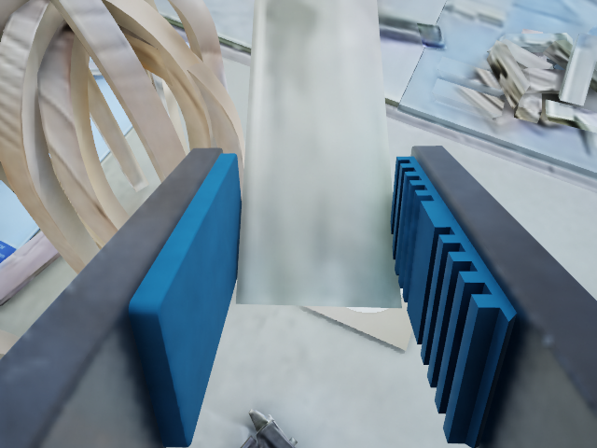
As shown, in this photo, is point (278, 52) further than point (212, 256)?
Yes

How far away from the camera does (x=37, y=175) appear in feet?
0.707

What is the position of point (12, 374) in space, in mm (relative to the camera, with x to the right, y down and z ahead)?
(-21, 11, 31)

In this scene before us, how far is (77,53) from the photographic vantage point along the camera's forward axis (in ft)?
0.673

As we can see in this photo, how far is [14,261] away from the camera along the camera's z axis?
40.3cm

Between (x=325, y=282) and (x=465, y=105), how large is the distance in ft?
1.784

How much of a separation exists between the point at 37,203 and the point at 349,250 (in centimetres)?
20.8

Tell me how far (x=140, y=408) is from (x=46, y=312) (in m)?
0.013

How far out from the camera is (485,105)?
1.801 feet

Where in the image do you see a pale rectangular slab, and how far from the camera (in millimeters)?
(299, 213), 83 millimeters

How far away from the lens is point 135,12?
0.208 m

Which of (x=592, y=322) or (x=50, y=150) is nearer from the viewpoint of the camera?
(x=592, y=322)

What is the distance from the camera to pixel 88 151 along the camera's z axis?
214mm

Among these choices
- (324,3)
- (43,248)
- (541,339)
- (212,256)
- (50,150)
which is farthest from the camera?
(43,248)

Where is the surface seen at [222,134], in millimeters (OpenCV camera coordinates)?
(-48, -56, 265)

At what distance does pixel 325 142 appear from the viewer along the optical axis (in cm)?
9.0

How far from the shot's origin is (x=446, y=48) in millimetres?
615

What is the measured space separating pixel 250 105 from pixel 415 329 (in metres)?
0.058
